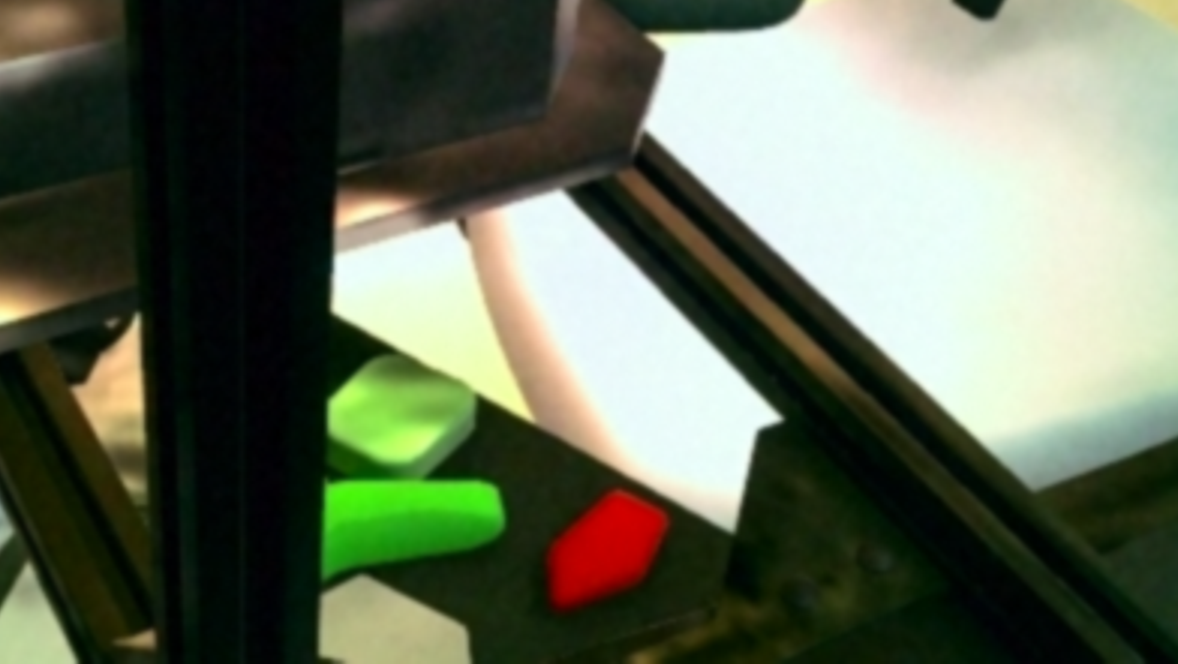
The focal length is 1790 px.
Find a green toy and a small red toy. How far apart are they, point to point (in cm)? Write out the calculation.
Green toy: at (416, 506), depth ~ 57.7 cm
Small red toy: at (578, 557), depth ~ 57.7 cm
Difference across the image ~ 5.5 cm
Depth difference = 57.7 - 57.7 = 0.0 cm
Distance = sqrt(difference across the image**2 + depth difference**2) = sqrt(5.5**2 + 0.0**2) = 5.5 cm
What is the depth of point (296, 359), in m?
0.235
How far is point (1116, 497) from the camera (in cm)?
40.5
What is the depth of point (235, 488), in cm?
24.4
